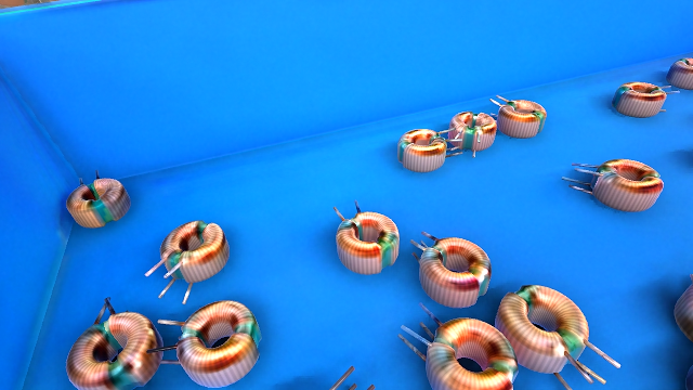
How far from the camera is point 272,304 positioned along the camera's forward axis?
0.123 m

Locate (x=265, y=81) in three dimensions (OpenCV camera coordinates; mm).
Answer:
(-38, -54, 181)

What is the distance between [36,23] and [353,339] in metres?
0.164

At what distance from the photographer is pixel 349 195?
16.3 cm

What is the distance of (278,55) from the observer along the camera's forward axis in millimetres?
176

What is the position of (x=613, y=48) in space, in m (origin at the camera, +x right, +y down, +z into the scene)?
(0.167, -0.092, 0.237)

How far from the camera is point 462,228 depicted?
0.144 meters

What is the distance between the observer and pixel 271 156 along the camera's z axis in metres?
0.191

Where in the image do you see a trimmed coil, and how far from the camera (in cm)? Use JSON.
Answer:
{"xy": [469, 130], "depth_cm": 17.8}

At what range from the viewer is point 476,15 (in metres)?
0.197

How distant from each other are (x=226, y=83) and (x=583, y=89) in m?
0.204

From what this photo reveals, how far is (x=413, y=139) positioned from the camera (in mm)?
175

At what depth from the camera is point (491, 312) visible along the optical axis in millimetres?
116

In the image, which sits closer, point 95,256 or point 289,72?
point 95,256

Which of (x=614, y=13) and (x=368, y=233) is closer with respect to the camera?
(x=368, y=233)

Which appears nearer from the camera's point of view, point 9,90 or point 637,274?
point 637,274

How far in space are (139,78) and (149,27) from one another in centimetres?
2.2

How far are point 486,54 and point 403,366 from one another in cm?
17.5
